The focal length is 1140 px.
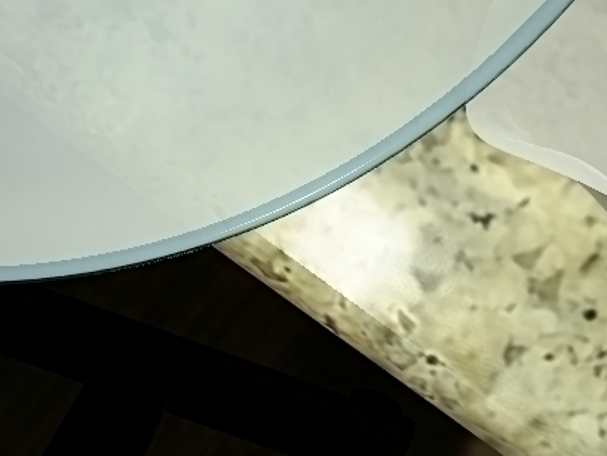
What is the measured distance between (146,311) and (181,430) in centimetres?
15.6

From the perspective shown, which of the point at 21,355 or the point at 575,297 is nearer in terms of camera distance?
the point at 575,297

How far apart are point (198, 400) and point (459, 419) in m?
0.91

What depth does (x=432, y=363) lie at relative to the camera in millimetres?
322

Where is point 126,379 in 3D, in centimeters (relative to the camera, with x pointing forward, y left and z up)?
(113.7, 17.5, -15.0)

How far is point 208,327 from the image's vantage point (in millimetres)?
1323

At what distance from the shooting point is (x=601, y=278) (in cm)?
31.0

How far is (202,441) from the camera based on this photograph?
1.37 meters

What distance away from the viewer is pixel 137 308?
132.3 cm

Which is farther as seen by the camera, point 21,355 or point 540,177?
point 21,355

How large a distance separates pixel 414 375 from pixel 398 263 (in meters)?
0.04

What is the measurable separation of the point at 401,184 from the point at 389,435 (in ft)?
3.10

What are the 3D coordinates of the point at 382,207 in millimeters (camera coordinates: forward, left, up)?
(309, -21, 6)

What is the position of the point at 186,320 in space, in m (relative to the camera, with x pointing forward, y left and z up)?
(1.323, 0.135, -0.106)

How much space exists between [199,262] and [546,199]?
1012 mm

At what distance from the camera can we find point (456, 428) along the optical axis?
133.7cm

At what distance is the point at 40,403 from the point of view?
1.37 metres

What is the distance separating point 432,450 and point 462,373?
1.06 meters

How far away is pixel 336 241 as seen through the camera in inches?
12.33

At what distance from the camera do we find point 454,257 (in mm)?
312
